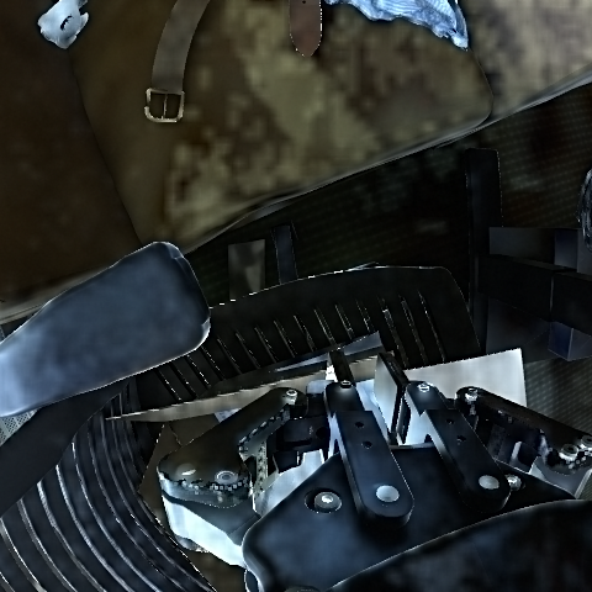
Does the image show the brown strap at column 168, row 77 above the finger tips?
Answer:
Yes.
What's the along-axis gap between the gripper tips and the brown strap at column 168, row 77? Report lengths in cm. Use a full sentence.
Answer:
Looking down the gripper's axis, the fingertips are behind the brown strap at column 168, row 77 by 24.9cm.
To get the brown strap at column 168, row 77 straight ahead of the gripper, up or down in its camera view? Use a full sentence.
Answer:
In the camera picture, the jaws need to travel toward the brown strap at column 168, row 77 by going up.
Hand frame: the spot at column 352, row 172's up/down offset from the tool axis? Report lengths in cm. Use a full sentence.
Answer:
The vertical component of the spot at column 352, row 172's offset from the gripper axis, in the wrist image, is 14.0cm up.
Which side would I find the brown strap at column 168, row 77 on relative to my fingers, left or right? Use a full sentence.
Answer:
For alignment with the brown strap at column 168, row 77, the direction of travel is left.
